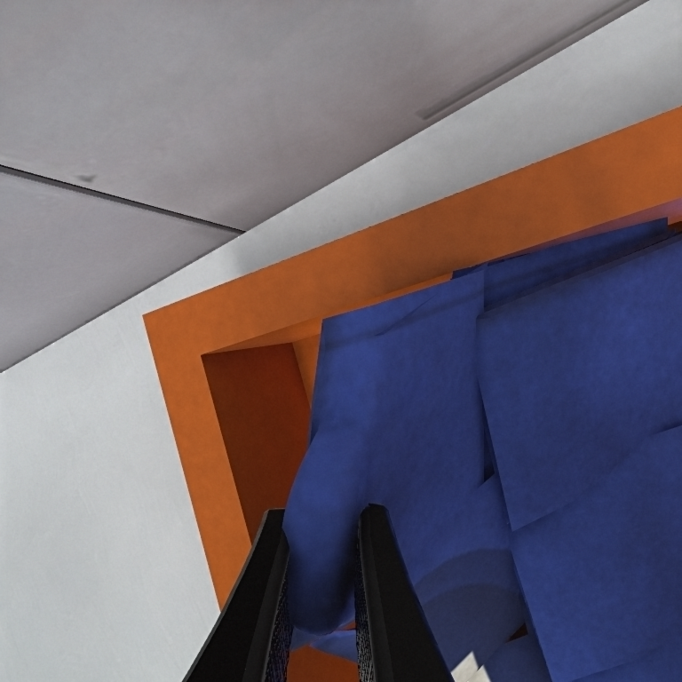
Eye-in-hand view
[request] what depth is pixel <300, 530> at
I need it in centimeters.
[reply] I'd say 9 cm.
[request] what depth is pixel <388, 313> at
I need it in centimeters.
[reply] I'd say 11 cm.
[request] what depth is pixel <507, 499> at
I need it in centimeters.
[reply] I'd say 16 cm.
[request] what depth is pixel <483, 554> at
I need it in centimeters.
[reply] I'd say 16 cm.
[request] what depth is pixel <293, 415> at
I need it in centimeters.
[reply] I'd say 23 cm.
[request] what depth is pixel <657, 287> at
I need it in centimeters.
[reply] I'd say 15 cm.
